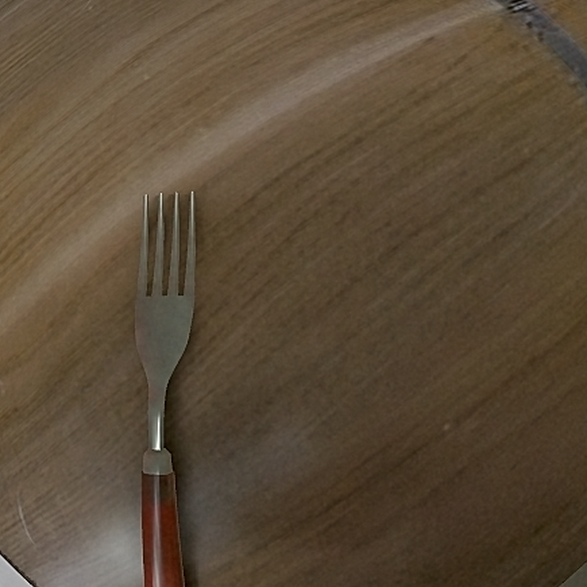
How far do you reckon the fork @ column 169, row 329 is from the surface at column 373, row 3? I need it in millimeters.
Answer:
As the crow flies, the fork @ column 169, row 329 to the surface at column 373, row 3 is 170 millimetres.
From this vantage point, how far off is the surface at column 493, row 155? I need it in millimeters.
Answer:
In this image, the depth of the surface at column 493, row 155 is roughly 160 millimetres.
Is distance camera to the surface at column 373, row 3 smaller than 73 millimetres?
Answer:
no
